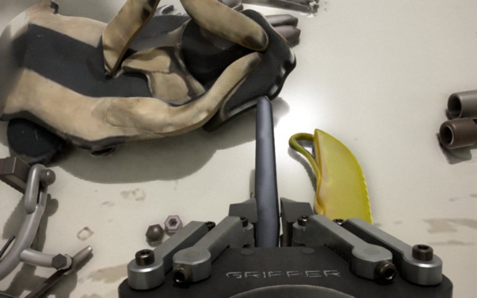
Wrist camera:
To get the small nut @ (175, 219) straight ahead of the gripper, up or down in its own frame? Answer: down
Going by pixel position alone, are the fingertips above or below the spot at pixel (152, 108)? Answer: below
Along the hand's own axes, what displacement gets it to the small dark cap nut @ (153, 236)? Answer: left: 70 mm, down: 30 mm, forward: 22 mm
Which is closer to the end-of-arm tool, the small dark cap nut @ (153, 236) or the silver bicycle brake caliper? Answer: small dark cap nut
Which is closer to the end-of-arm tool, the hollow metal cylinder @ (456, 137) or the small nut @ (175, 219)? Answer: small nut
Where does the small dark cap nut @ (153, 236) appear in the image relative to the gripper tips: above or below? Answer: below
